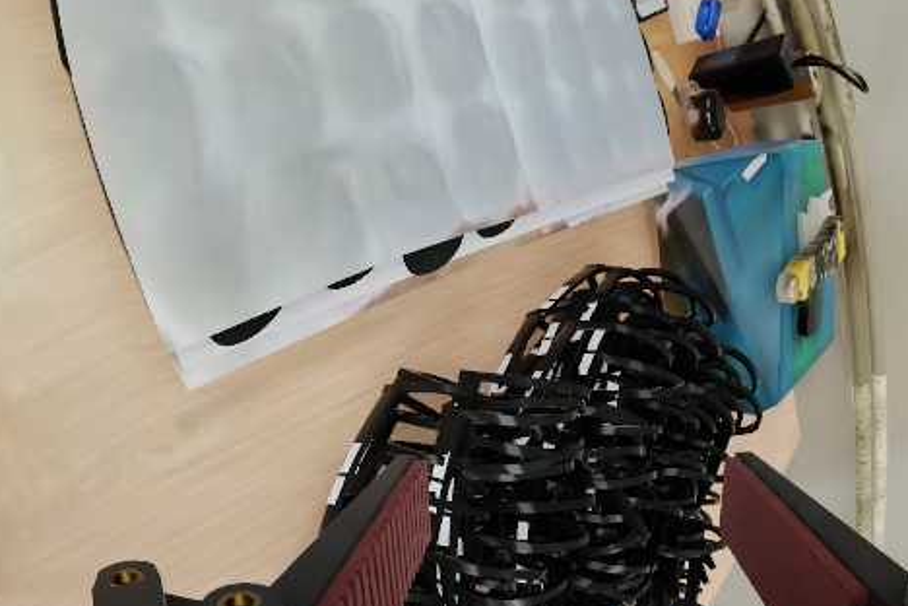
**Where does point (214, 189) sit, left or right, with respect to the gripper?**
left

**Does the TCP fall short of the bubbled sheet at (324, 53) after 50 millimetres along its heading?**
yes

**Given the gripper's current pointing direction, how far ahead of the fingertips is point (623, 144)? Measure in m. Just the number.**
0.261

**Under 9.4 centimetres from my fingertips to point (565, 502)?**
no

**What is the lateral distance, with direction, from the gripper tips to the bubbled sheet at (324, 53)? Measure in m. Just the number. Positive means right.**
-0.103

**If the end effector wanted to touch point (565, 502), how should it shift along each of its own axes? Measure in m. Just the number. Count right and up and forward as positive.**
0.002, -0.055, 0.122

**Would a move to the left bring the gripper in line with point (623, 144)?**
no

